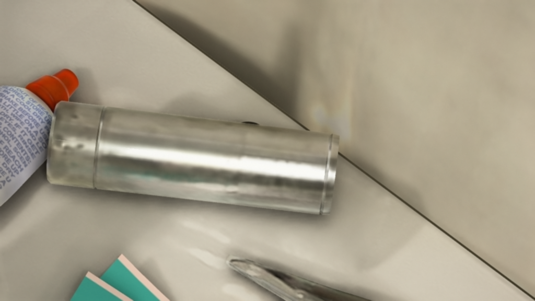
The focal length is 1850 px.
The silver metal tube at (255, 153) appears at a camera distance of 51.8 centimetres.
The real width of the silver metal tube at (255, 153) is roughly 2.3 centimetres.
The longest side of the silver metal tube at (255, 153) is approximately 8.1 centimetres.
